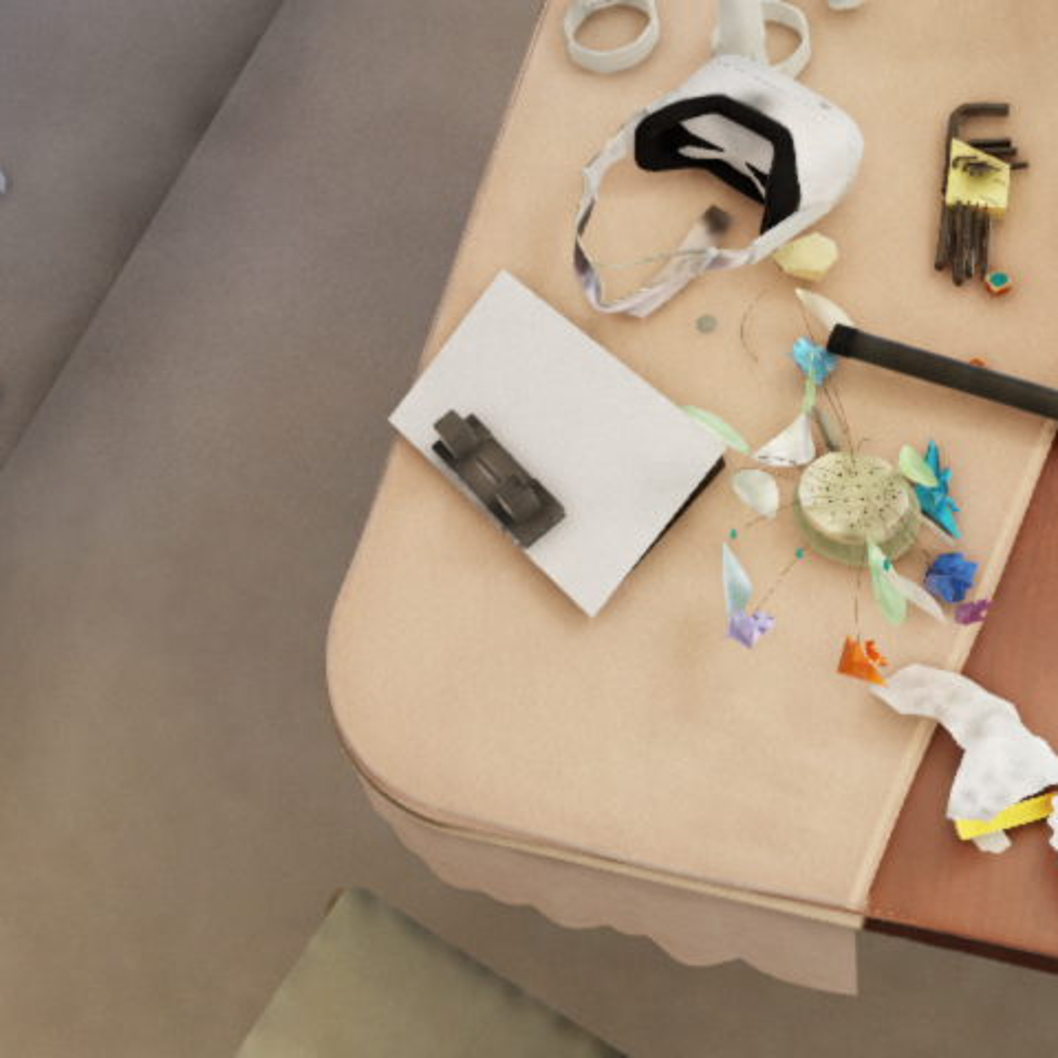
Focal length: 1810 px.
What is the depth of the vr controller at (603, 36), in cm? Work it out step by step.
Actual size ≈ 9.4 cm
Edge pixels: (567, 36), (659, 36)
Apparent size = 659 − 567 = 92 px
Depth = focal length × actual size ÷ apparent size = 1810 × 9.4 ÷ 92 = 184.9 cm
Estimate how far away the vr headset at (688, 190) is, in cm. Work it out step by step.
Actual size ≈ 26.3 cm
Edge pixels: (573, 268), (826, 99)
Apparent size = √((826 − 573)² + (268 − 99)²) = 304 px
Depth = focal length × actual size ÷ apparent size = 1810 × 26.3 ÷ 304 = 156.6 cm
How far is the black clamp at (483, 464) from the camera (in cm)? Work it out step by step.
Actual size ≈ 14.0 cm
Edge pixels: (438, 418), (548, 531)
Apparent size = √((548 − 438)² + (531 − 418)²) = 158 px
Depth = focal length × actual size ÷ apparent size = 1810 × 14.0 ÷ 158 = 160.4 cm
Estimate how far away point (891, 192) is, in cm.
164.2
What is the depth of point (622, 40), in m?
1.81
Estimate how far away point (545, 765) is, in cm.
150.6
